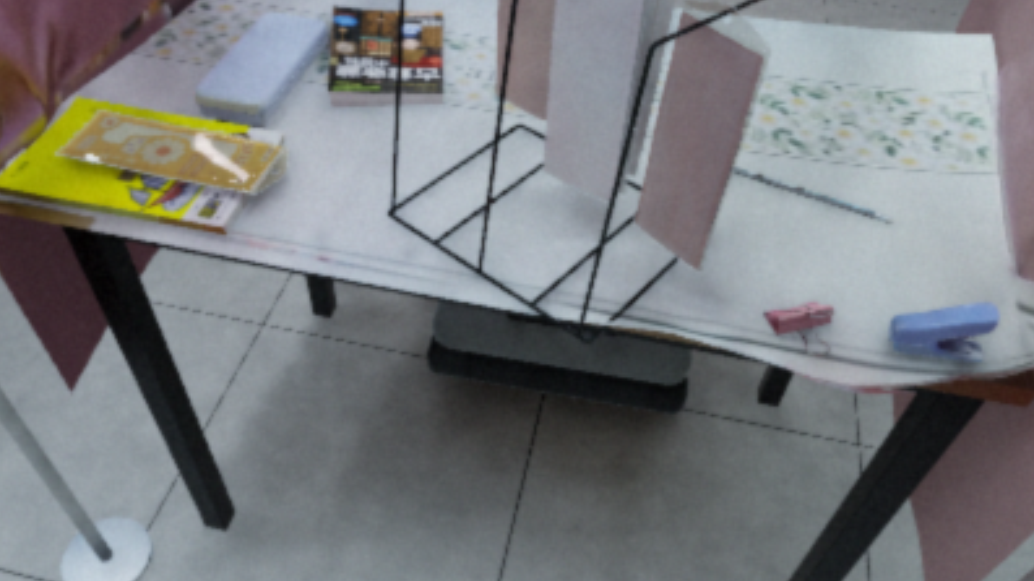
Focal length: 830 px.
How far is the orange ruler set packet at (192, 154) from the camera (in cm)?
92.2
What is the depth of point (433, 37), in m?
1.069
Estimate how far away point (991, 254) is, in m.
0.821
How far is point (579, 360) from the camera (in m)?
1.474
